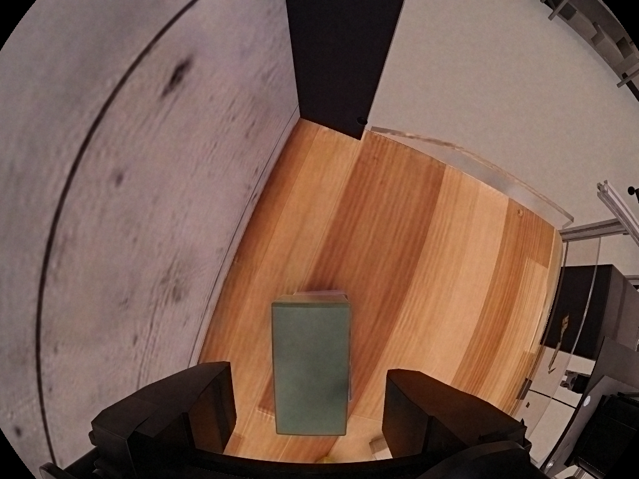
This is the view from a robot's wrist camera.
pixel (584,226) camera distance (cm): 27
pixel (246,294) z-depth (cm): 15
pixel (296,368) compared to pixel (267,355), nearer: pixel (296,368)
range to pixel (477,417) (cm): 4
pixel (294,337) camera range (cm): 9
depth reading for pixel (390,337) (cm): 15
